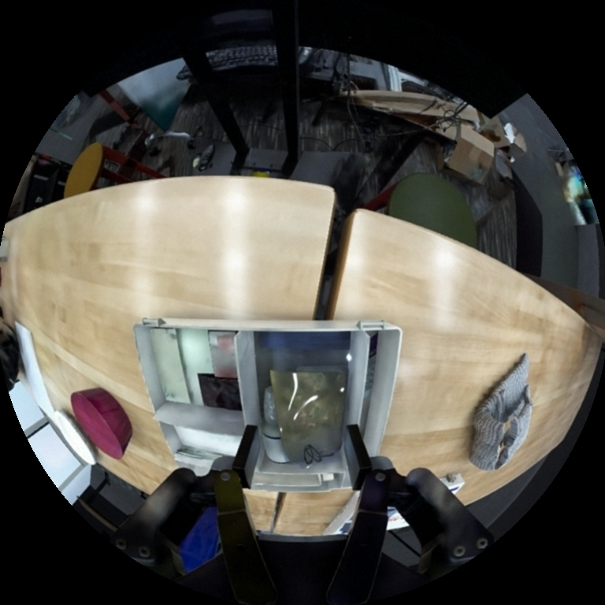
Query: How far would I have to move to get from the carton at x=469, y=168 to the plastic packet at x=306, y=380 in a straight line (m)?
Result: 1.562
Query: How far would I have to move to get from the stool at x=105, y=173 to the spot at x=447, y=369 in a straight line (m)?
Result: 1.552
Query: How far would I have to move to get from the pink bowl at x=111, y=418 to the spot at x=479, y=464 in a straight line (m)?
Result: 0.547
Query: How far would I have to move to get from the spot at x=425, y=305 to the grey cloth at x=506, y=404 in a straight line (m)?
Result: 0.230
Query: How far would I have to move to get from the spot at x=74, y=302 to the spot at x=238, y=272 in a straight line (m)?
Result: 0.282
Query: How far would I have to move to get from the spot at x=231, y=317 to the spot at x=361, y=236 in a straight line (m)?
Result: 0.139
